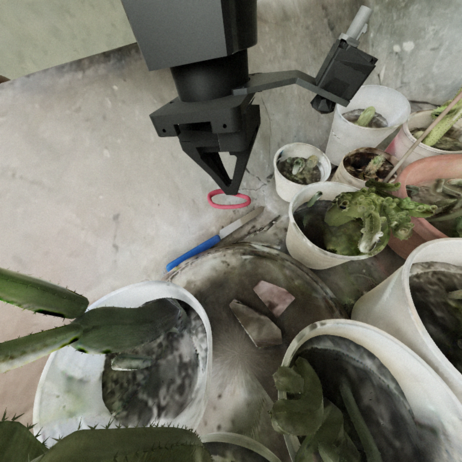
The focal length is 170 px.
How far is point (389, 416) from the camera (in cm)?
12.3
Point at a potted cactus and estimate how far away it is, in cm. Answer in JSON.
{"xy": [12, 438], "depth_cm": 3.0}
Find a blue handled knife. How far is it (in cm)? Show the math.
Pixel: (248, 216)
Endpoints: (167, 270), (263, 207)
Size in pixels = sqrt((263 - 167)^2 + (270 - 207)^2) = 115 px
True size: about 20.0 cm
Depth = focal length * true size / size in pixels = 170 * 20.0 / 115 = 29.6 cm
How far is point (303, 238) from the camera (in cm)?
19.4
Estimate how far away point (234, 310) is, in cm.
20.3
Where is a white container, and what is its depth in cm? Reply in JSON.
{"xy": [56, 396], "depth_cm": 10.8}
